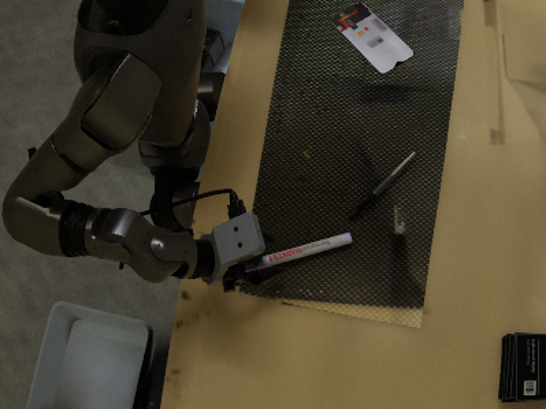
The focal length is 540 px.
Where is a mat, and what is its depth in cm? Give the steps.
Location: (368, 125)
Edges: (273, 85), (450, 114)
Apparent size = sqrt((450 - 273)**2 + (114 - 85)**2) = 179 px
Actual size ~ 28.6 cm
Depth = focal length * actual size / apparent size = 540 * 28.6 / 179 = 86.3 cm
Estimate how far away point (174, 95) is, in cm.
64.4
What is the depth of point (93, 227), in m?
0.581
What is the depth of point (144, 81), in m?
0.558
